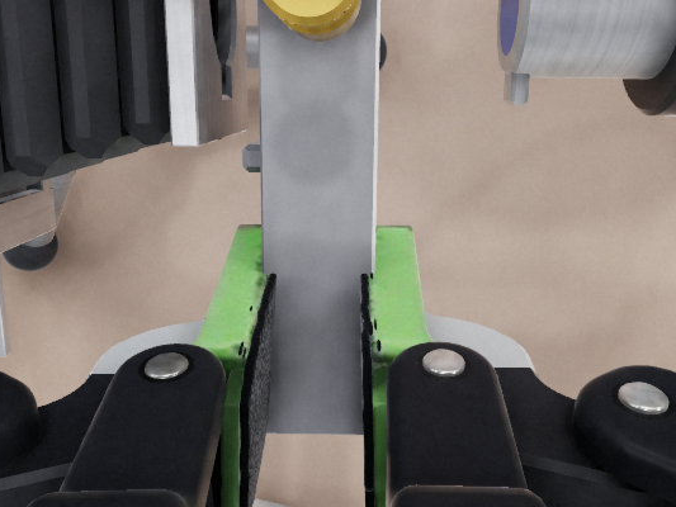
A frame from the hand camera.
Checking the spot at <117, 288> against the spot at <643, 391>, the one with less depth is the spot at <643, 391>.
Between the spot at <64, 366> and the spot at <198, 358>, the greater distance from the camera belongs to the spot at <64, 366>.
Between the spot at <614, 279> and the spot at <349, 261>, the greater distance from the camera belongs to the spot at <614, 279>.
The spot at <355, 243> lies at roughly 9.5 cm from the camera.
